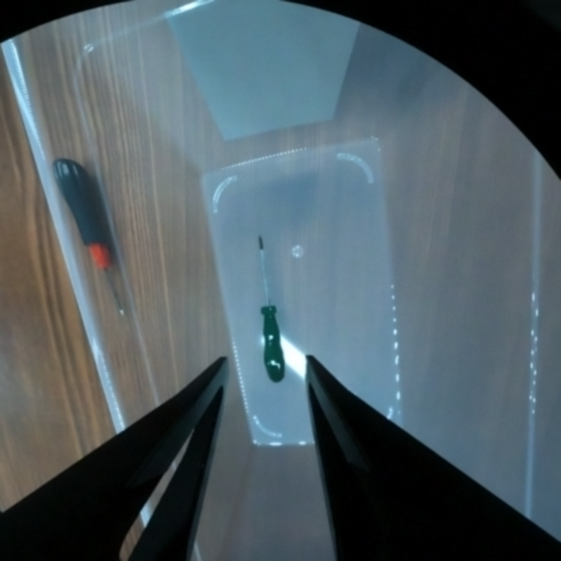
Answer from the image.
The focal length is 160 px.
I need to know: is the green-handled screwdriver at pixel (271,337) over 20 centimeters from the camera? No
Need to know the nearer one: the surface at (62,424) or the surface at (102,2). The surface at (102,2)
Is the surface at (96,415) more in the foreground than the surface at (198,416)? No
What depth does the camera see the surface at (46,379) at? Round it. 19 centimeters
Say the depth of the surface at (104,406). Round it. 19 centimeters
How far does the surface at (0,332) lie from the point of view of this shot? Round it. 19 centimeters
